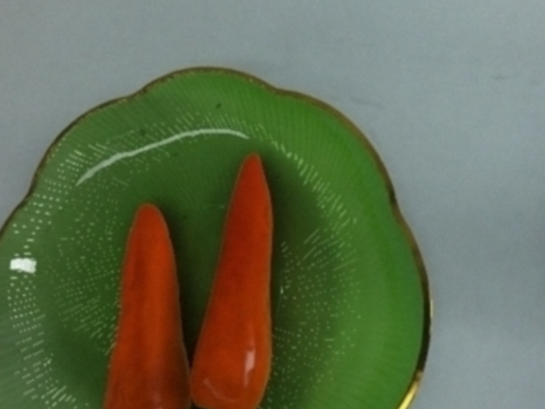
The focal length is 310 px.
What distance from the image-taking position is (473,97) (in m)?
0.176

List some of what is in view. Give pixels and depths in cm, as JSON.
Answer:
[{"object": "orange carrot", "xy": [226, 342], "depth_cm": 14.5}]

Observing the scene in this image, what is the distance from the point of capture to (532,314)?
0.144 meters

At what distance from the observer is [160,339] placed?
0.548 feet

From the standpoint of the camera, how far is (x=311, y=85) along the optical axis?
0.207m

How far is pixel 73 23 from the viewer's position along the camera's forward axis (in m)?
0.285

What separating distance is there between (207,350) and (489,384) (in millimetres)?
140

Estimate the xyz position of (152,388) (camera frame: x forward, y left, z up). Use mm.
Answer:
(155, 58, -93)

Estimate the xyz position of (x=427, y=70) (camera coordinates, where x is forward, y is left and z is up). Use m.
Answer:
(0.187, -0.098, 0.082)

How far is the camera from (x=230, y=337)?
0.146 m

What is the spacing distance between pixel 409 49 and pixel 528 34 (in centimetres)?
6.6

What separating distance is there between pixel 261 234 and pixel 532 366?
0.492 feet

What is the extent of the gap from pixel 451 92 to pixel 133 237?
21.1 centimetres

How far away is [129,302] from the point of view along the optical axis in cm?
17.6

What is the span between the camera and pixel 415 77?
18.8 cm
